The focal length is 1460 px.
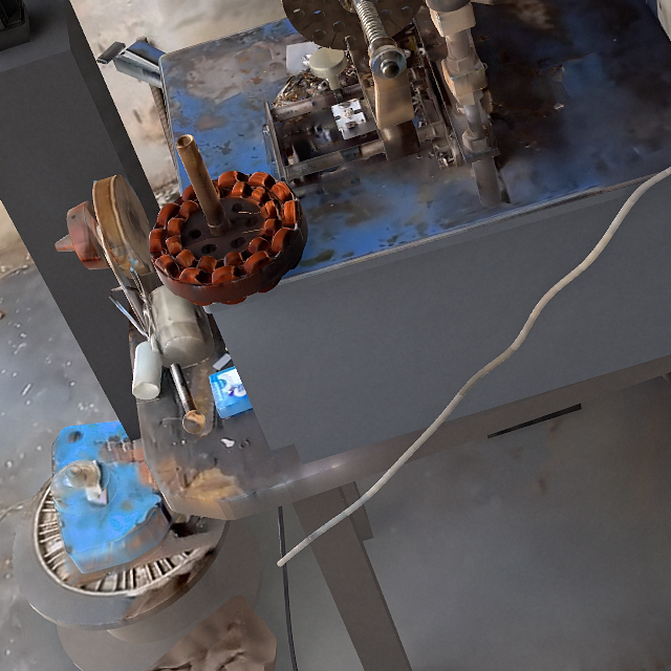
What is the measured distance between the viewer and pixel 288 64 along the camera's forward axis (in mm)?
1375

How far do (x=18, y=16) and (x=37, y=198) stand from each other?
8.28 inches

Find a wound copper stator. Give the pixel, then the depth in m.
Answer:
[226,216], 1.192 m

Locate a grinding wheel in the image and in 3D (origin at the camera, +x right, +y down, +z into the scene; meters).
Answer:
(132, 246), at (-0.207, -0.090, 1.491)

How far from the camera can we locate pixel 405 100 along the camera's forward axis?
45.71 inches

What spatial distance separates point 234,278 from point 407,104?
7.78 inches

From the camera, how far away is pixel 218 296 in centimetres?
116.6

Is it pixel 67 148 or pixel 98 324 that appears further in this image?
pixel 98 324

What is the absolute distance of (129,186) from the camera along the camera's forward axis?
156.3 centimetres

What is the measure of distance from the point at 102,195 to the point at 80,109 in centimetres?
12.3

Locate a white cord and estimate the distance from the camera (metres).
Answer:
[642, 189], 1.173 metres

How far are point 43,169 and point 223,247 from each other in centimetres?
49.2

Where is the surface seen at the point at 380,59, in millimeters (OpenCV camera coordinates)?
(33, -206, 1088)

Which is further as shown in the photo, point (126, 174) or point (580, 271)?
point (126, 174)

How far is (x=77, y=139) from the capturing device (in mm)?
1586

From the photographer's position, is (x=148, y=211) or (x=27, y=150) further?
(x=148, y=211)

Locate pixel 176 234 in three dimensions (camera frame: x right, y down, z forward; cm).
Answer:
(-13.2, -8.4, 121.0)

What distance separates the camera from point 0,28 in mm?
1510

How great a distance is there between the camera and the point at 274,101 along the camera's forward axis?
1.354m

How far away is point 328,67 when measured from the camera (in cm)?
127.3
